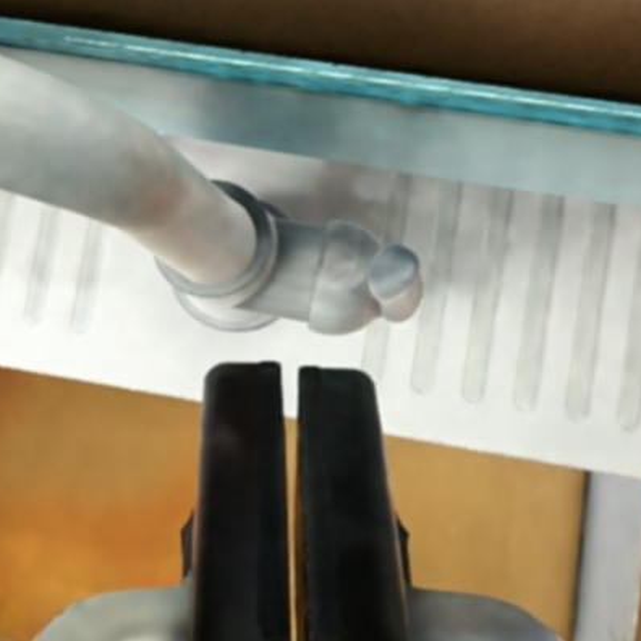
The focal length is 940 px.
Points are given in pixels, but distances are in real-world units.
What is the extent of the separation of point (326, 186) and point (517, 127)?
149 mm

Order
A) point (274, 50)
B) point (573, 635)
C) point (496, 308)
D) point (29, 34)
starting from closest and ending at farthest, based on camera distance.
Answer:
point (29, 34)
point (274, 50)
point (496, 308)
point (573, 635)

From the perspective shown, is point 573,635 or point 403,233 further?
point 573,635

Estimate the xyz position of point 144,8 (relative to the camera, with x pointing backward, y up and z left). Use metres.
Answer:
(-0.202, 0.069, 0.039)

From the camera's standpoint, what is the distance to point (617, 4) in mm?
197

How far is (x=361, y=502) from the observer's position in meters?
0.08

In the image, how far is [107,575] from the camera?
1.425 feet

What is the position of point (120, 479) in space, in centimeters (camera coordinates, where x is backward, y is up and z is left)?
(-44.1, -7.4, 9.3)

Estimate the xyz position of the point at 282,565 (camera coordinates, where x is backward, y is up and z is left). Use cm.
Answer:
(-7.1, -1.8, 0.3)

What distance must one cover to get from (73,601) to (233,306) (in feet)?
0.68

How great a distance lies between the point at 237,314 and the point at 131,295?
5.1 centimetres

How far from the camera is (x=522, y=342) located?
0.35m

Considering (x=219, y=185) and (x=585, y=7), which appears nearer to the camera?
(x=585, y=7)

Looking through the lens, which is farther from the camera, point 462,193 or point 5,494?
point 5,494

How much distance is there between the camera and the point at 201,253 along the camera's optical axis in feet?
0.71

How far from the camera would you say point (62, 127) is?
0.466 feet

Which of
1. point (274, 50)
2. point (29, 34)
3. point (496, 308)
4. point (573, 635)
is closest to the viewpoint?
point (29, 34)

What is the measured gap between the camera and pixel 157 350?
0.35 m

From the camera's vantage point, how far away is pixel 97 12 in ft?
0.67

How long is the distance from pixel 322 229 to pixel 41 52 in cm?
13.1

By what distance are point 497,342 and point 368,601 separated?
0.929 feet

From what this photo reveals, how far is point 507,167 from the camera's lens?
10.18 inches

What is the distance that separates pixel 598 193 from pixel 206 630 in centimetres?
23.7
